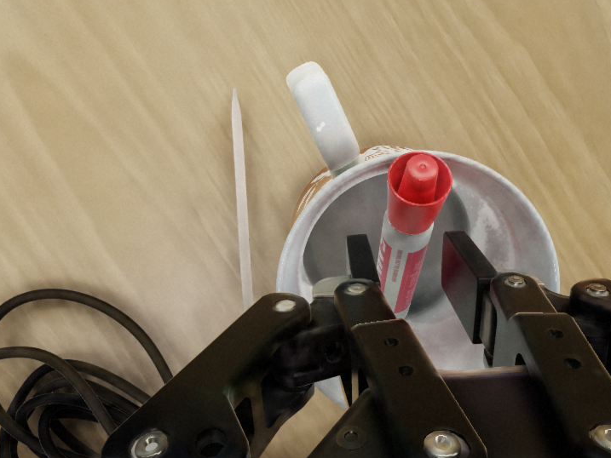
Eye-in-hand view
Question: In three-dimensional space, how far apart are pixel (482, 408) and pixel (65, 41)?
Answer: Best guess: 0.239 meters.

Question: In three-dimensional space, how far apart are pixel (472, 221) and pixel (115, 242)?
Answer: Best guess: 0.175 meters.

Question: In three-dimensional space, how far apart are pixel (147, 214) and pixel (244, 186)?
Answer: Best guess: 0.058 meters.

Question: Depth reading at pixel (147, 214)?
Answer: Approximately 0.249 meters.

